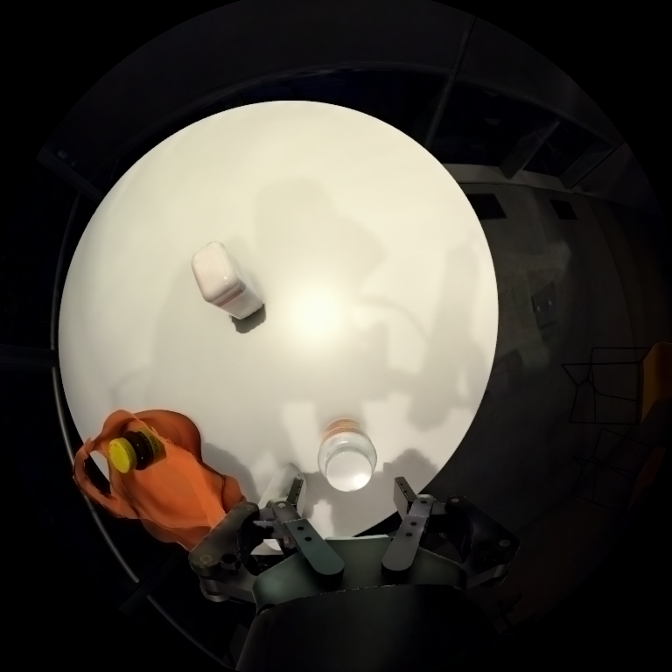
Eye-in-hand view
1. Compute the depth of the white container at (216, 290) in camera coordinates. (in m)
approx. 0.199 metres
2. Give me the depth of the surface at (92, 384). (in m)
approx. 0.278 metres
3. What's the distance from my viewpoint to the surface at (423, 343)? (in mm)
approx. 288 millimetres
